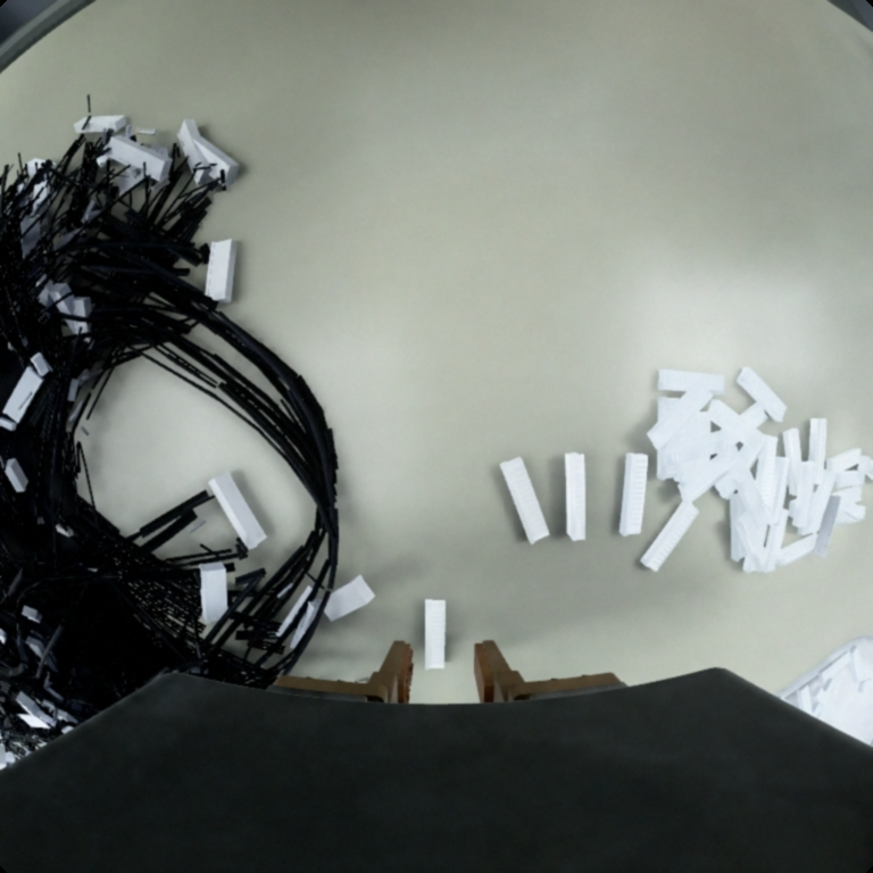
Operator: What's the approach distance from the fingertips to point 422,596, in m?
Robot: 0.008 m.
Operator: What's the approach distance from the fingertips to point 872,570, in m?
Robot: 0.015 m.
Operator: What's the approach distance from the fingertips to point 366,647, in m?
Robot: 0.013 m.
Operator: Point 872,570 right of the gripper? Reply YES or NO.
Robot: YES.
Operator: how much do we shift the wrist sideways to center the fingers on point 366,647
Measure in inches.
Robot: 1.2 in to the left.
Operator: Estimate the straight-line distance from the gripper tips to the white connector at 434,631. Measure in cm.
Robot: 1.1 cm.
